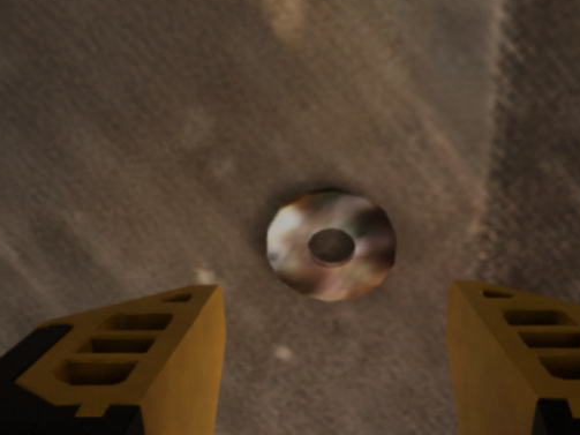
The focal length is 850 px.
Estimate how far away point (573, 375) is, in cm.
12.6
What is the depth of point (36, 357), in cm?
12.5
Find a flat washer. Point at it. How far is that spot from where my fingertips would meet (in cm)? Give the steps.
Where the fingertips would meet: at (337, 311), depth: about 17.2 cm
Flat washer: at (330, 202), depth: about 18.9 cm
Ahead = object depth - fingertip depth = 18.9 - 17.2 = 1.7 cm
Right of the fingertips: about -0.2 cm
Down from the fingertips: about -2.2 cm
Total distance = sqrt(ahead^2 + right^2 + down^2) = sqrt(1.7^2 + (-0.2)^2 + (-2.2)^2) = 2.8 cm
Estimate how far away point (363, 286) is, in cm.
20.1
